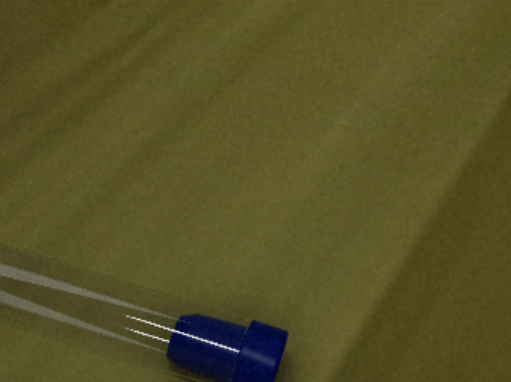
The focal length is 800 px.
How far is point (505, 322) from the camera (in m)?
0.189
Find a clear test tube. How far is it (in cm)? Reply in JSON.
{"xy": [201, 334], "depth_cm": 15.5}
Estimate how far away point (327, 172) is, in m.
0.210
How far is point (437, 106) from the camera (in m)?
0.234
